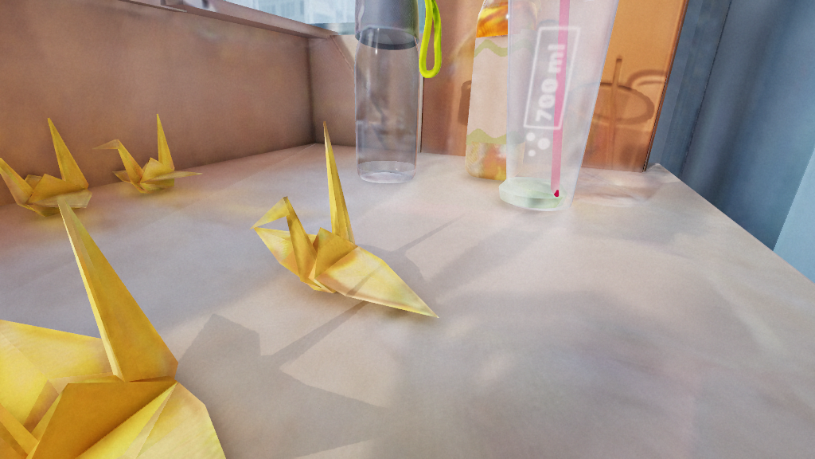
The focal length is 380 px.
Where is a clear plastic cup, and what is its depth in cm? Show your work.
Pixel: (540, 134)
Opposite edges: (507, 101), (595, 106)
Apparent size = sqrt((595 - 507)**2 + (106 - 101)**2) = 88 px
Real size ~ 6.7 cm
Distance = focal length * real size / apparent size = 380 * 6.7 / 88 = 28.9 cm
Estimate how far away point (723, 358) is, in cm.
14.3
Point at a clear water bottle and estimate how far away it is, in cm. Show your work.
Pixel: (395, 114)
Opposite edges: (387, 28), (387, 183)
Apparent size = 183 - 28 = 155 px
Real size ~ 14.1 cm
Distance = focal length * real size / apparent size = 380 * 14.1 / 155 = 34.6 cm
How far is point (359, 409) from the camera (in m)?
0.12
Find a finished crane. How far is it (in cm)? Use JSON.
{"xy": [334, 260], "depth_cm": 17.9}
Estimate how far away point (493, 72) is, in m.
0.38
